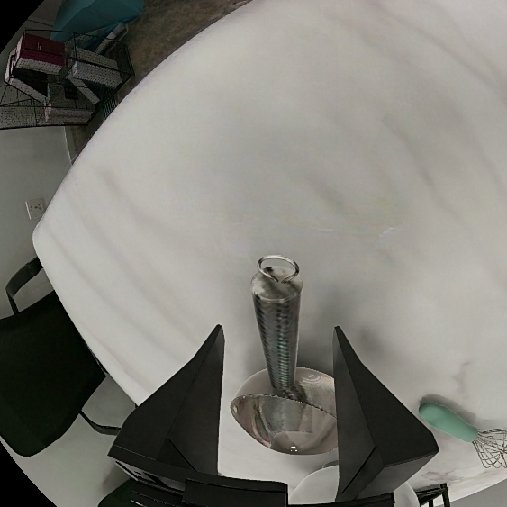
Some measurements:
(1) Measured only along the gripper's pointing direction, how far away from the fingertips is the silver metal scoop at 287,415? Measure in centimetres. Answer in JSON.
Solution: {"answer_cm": 4.0}
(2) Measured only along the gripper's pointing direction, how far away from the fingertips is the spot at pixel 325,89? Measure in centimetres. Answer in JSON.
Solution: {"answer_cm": 3.7}
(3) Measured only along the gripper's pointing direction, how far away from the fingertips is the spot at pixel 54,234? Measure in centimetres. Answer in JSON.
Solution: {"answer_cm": 8.7}
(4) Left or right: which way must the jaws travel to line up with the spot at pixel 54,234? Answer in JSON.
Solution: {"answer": "left"}
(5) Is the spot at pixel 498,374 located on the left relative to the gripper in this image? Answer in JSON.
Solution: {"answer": false}
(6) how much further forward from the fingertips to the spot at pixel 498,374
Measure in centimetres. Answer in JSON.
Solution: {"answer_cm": 0.5}
